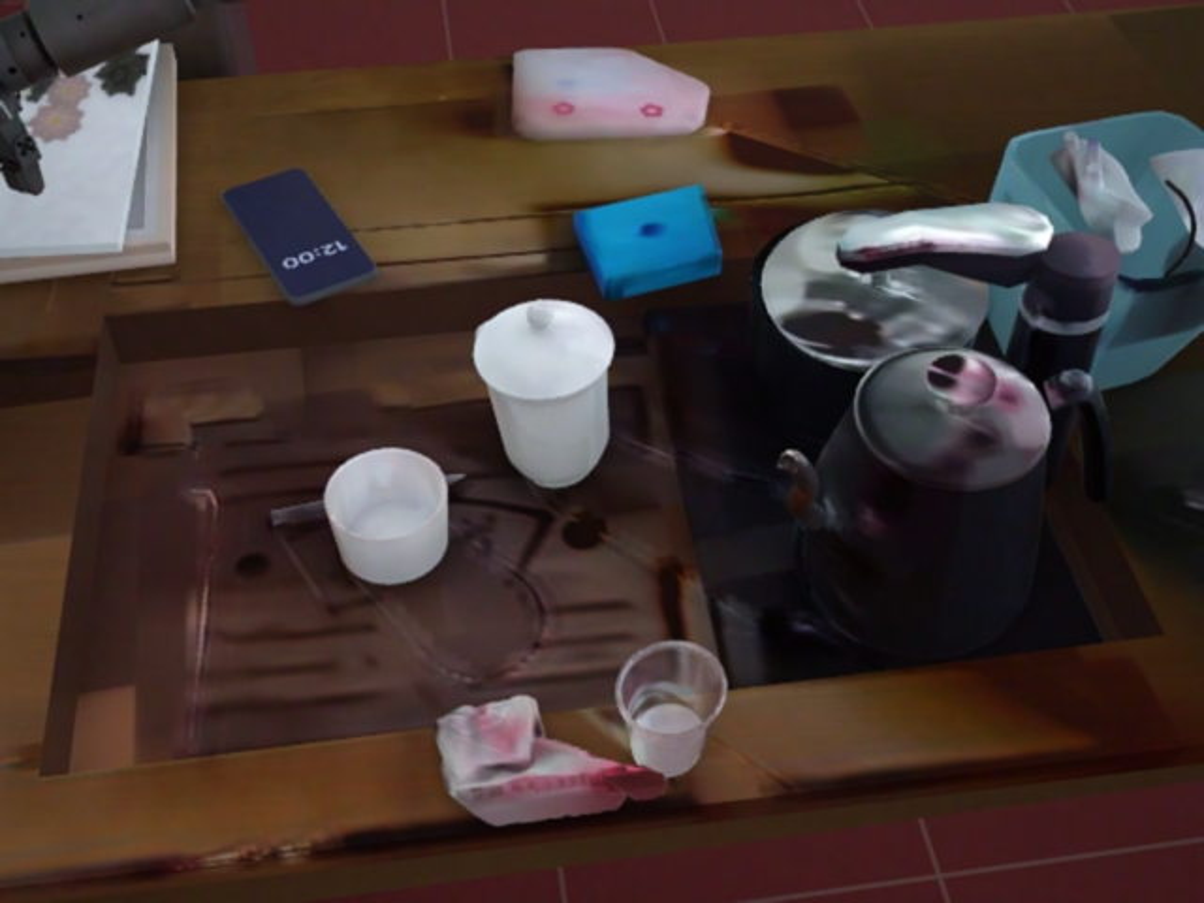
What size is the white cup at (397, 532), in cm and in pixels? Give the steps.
Actual span: about 8.9 cm
Endpoints: (371, 451), (413, 579)
Span in pixels = sqrt((413 - 371)^2 + (579 - 451)^2) = 135 px
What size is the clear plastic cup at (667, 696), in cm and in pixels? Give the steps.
Actual span: about 7.2 cm
Endpoints: (637, 761), (692, 643)
Span in pixels = sqrt((692 - 637)^2 + (761 - 643)^2) = 130 px
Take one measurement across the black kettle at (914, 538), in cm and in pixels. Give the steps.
Actual span: about 15.8 cm
Endpoints: (786, 505), (1034, 570)
Span in pixels = sqrt((1034 - 786)^2 + (570 - 505)^2) = 256 px
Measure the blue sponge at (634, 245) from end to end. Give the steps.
Actual span: about 10.1 cm
Endpoints: (585, 258), (714, 226)
Span in pixels = sqrt((714 - 585)^2 + (258 - 226)^2) = 133 px
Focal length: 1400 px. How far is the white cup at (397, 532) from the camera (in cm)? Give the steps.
Distance from the camera = focal length * actual span / span in pixels = 1400 * 8.9 / 135 = 92.3 cm
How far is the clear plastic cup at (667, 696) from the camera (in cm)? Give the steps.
Distance from the camera = focal length * actual span / span in pixels = 1400 * 7.2 / 130 = 77.5 cm
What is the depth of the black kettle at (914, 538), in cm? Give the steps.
Distance from the camera = focal length * actual span / span in pixels = 1400 * 15.8 / 256 = 86.4 cm
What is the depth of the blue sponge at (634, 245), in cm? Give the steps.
Distance from the camera = focal length * actual span / span in pixels = 1400 * 10.1 / 133 = 106.3 cm
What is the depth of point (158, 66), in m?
1.181
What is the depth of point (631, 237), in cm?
105.0
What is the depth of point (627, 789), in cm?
73.5
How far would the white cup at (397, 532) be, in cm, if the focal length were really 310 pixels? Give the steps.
Distance from the camera = focal length * actual span / span in pixels = 310 * 8.9 / 135 = 20.4 cm
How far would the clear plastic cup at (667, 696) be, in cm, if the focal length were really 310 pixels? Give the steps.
Distance from the camera = focal length * actual span / span in pixels = 310 * 7.2 / 130 = 17.2 cm
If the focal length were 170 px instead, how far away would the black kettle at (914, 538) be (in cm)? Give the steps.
Distance from the camera = focal length * actual span / span in pixels = 170 * 15.8 / 256 = 10.5 cm
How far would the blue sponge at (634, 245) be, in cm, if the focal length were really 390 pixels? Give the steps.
Distance from the camera = focal length * actual span / span in pixels = 390 * 10.1 / 133 = 29.6 cm
